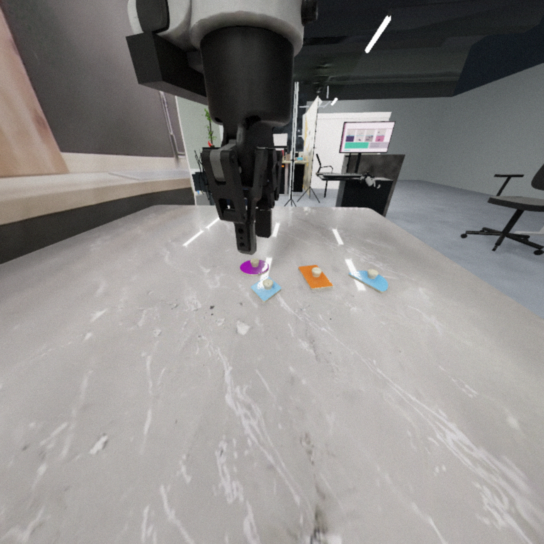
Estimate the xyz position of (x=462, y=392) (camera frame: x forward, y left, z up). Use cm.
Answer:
(13.1, -13.4, -8.5)

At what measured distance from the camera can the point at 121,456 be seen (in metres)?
0.104

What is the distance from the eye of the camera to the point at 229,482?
9.6cm

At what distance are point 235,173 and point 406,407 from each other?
8.10 inches

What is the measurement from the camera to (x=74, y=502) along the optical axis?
9.0 cm

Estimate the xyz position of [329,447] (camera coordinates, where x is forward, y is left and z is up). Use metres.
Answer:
(0.107, -0.033, -0.100)

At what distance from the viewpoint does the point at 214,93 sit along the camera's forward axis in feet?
0.477

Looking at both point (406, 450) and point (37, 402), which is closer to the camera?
point (406, 450)

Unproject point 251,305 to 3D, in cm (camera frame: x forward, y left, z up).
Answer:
(20.7, 2.3, -3.7)

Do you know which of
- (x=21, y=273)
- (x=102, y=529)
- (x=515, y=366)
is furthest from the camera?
(x=21, y=273)

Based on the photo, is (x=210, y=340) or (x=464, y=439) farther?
(x=210, y=340)

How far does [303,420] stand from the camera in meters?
0.118

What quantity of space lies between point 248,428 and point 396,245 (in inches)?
14.32

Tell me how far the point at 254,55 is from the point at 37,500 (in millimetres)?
282

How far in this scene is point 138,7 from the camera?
5.34 inches

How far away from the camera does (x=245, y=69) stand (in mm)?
132

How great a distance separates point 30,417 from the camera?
11.9 centimetres

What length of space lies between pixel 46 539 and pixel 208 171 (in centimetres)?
21.2

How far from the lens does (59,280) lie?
0.821 ft

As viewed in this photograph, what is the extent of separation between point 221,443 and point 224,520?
28mm

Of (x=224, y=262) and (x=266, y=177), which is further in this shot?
(x=224, y=262)

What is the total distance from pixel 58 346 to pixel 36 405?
0.055 metres

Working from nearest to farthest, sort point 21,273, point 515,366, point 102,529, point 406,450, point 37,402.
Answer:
point 102,529, point 406,450, point 37,402, point 515,366, point 21,273
